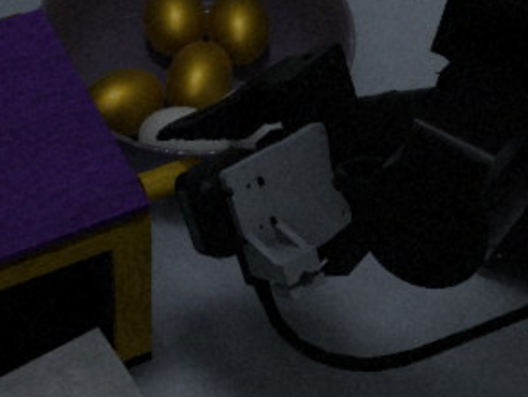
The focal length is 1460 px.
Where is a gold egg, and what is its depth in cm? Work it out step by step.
Pixel: (227, 24)
Endpoints: (214, 0), (264, 50)
Size in pixels = sqrt((264 - 214)**2 + (50 - 0)**2) = 71 px
Real size ~ 4.9 cm
Distance from the camera = focal length * real size / size in pixels = 1460 * 4.9 / 71 = 100.8 cm
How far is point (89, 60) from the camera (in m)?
1.02
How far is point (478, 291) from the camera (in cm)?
89.7
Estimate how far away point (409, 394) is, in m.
0.85
